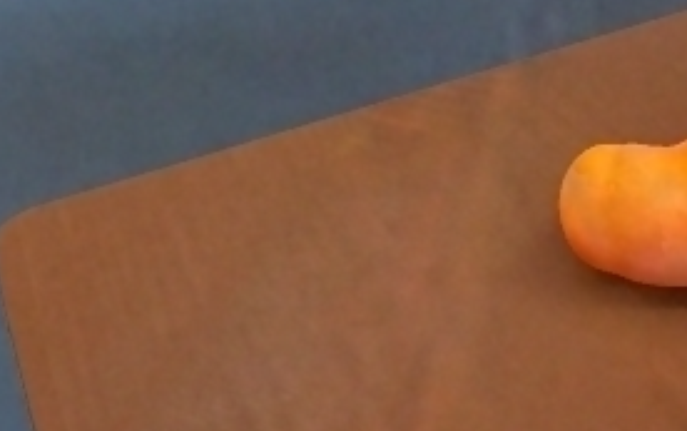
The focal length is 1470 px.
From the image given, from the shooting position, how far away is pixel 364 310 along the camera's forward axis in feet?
0.749

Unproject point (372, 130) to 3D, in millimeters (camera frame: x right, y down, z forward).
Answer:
(5, -16, 283)

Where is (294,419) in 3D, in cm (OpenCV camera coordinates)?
(-0.7, 2.8, 20.7)

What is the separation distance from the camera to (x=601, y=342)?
8.29 inches

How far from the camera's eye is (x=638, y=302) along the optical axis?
0.218 metres

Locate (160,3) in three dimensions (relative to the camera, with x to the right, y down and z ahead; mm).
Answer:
(-57, -66, 456)

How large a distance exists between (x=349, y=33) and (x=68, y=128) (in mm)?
97

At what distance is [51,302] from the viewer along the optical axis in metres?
0.247

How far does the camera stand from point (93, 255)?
259mm

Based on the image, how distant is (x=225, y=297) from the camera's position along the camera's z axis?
0.238 meters

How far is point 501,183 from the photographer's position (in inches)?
10.08

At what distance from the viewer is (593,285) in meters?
0.223

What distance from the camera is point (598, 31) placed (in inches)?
18.47
